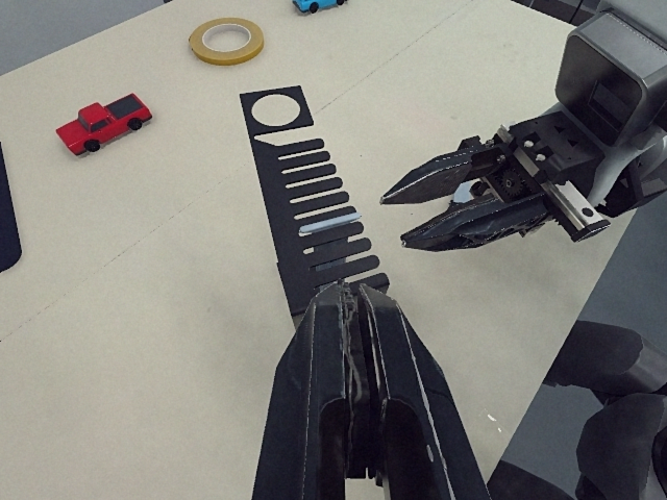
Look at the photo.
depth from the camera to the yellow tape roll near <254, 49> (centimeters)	48.7
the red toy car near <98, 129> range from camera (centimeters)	38.5
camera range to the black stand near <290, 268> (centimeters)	14.3
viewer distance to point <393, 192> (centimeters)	16.9
